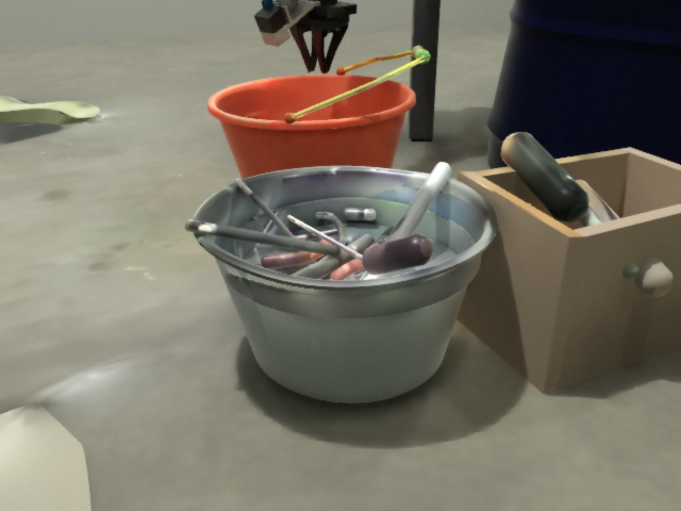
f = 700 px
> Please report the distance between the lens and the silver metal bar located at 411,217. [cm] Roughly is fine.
73 centimeters
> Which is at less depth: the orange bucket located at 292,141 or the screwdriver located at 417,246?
the screwdriver
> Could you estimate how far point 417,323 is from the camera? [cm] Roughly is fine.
65 centimeters
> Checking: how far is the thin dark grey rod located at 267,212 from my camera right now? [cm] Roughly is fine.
78 centimeters
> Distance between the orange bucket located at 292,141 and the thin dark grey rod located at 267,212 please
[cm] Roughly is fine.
19 centimeters
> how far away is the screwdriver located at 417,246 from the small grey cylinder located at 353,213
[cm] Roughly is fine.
25 centimeters
